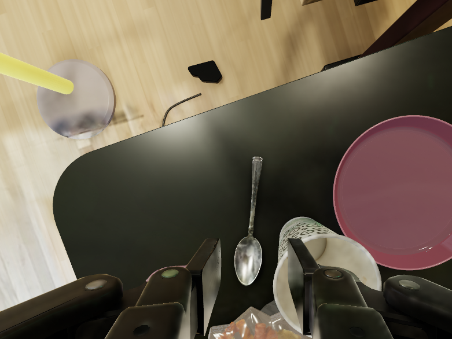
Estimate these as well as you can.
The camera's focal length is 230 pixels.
The straight-line distance between the gripper tips and the pink plate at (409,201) is 269 millimeters.
The fingertips will meet the silver spoon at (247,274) after a gripper-frame move of 8 millimeters left, 92 millimeters down and 181 millimeters forward.
The separation between the fingertips and the point at (265,258) measures 207 millimeters.
